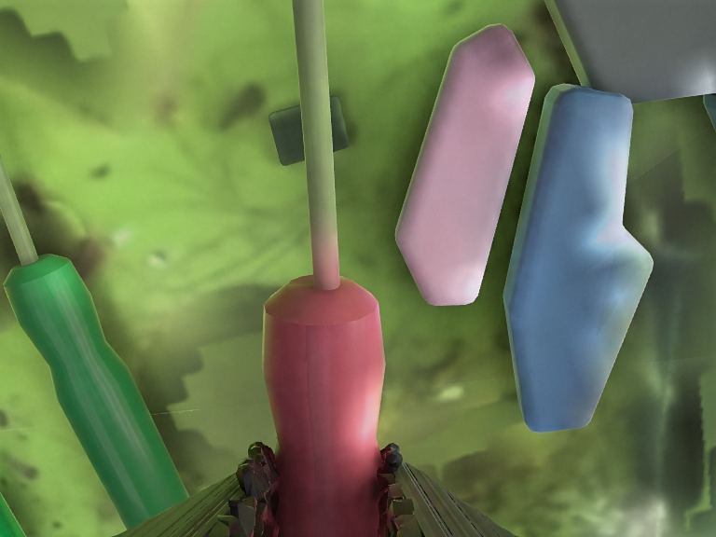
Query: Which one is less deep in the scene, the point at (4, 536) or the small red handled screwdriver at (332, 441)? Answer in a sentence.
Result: Of the point at (4, 536) and the small red handled screwdriver at (332, 441), the camera is closer to the small red handled screwdriver at (332, 441).
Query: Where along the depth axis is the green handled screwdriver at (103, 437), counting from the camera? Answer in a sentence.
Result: From the lens, the green handled screwdriver at (103, 437) is about 5.6 inches away.
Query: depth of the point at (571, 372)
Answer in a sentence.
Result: The distance from the camera to the point at (571, 372) is 5.4 inches.
